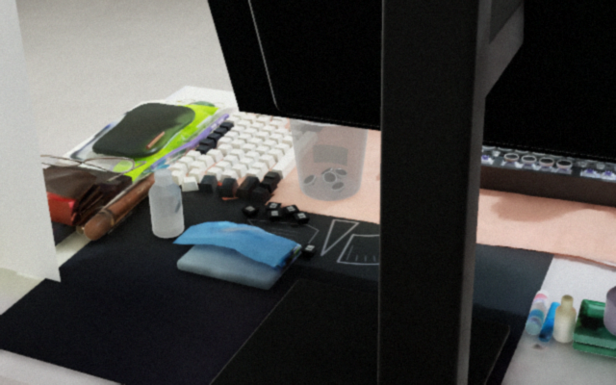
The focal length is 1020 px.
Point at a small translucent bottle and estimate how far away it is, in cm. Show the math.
Pixel: (166, 198)
Edges: (150, 211), (182, 208)
Apparent size = sqrt((182 - 150)**2 + (211 - 208)**2) = 32 px
Real size ~ 3.3 cm
Distance = focal length * real size / apparent size = 1020 * 3.3 / 32 = 105.2 cm
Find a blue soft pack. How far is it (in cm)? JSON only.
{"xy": [221, 232], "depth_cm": 102.1}
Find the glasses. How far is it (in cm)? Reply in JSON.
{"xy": [102, 163], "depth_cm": 113.8}
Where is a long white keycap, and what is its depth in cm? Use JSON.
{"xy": [290, 158], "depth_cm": 119.8}
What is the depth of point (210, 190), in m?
1.14
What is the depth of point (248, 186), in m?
1.14
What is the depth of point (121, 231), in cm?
107.3
